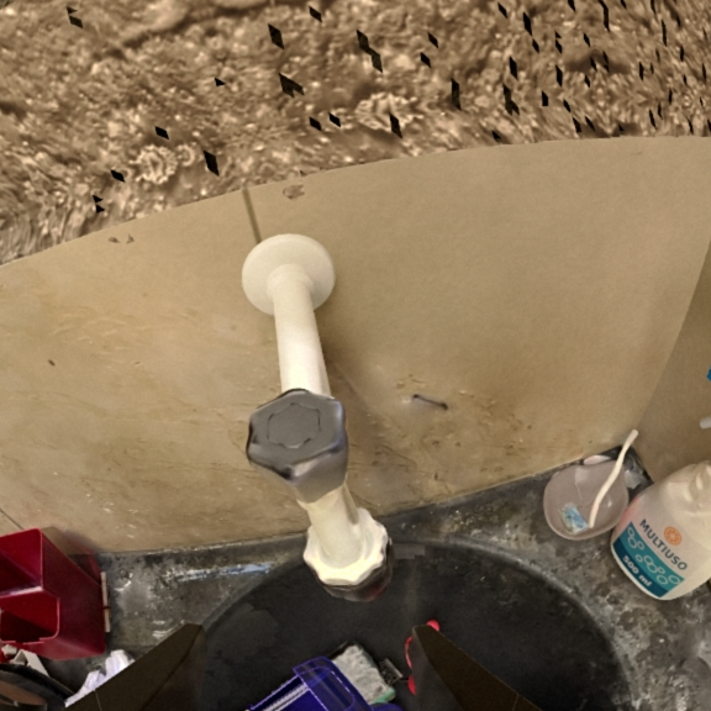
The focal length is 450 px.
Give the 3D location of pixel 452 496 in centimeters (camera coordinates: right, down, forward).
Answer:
(10.2, 14.6, 44.9)

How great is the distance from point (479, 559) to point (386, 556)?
0.326 meters

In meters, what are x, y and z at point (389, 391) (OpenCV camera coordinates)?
(0.024, 0.026, 0.325)

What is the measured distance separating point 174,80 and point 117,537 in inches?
17.09

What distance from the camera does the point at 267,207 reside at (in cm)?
21.9

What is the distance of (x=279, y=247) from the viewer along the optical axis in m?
0.228

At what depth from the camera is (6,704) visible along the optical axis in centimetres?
9.8

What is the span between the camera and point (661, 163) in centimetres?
23.7

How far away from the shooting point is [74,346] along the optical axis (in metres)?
0.249

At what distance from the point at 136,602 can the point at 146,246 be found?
40.1cm

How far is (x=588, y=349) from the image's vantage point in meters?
0.339

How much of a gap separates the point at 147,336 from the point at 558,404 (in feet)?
1.103

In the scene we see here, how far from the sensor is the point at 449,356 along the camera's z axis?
312mm

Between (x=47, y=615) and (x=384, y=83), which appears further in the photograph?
(x=47, y=615)

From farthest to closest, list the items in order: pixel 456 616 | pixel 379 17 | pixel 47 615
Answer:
1. pixel 456 616
2. pixel 47 615
3. pixel 379 17

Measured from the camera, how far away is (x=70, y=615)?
0.326 metres

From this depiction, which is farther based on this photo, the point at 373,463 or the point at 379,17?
the point at 373,463
